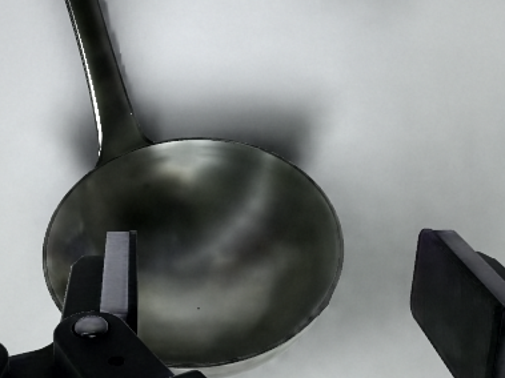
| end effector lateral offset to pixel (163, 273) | left 0.9 inches |
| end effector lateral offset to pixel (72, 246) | left 2.1 inches |
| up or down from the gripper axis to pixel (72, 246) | down |
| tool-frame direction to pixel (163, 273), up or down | down |
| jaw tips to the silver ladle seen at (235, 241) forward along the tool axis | 3.2 inches |
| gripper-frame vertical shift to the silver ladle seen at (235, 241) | down 1.2 inches |
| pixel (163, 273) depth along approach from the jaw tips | 3.0 inches |
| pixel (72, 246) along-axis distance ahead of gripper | 2.6 inches |
